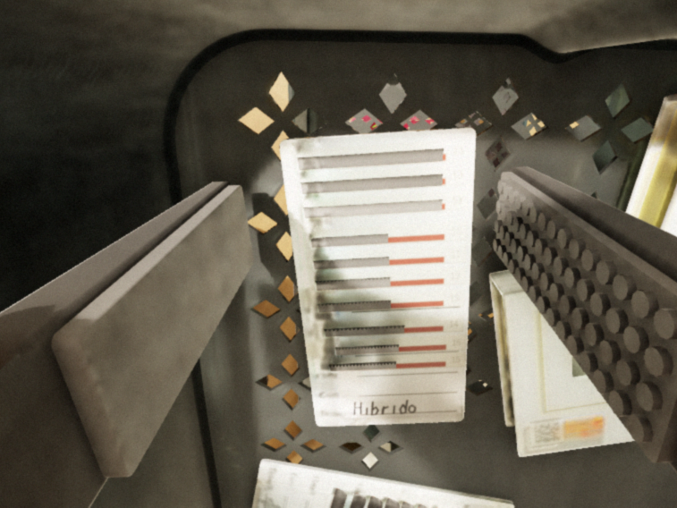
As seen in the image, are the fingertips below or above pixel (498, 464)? above
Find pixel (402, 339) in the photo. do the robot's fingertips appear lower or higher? higher
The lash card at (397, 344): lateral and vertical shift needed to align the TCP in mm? 9 to the right / 45 down
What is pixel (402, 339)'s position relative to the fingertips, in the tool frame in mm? 11 to the right / 45 down / 8 forward
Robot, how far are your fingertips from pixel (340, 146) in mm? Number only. 19
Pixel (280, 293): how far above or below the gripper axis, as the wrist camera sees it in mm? 30 down
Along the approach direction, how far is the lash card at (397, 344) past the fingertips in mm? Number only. 6
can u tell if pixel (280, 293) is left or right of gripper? left
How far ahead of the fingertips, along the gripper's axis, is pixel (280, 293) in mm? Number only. 10
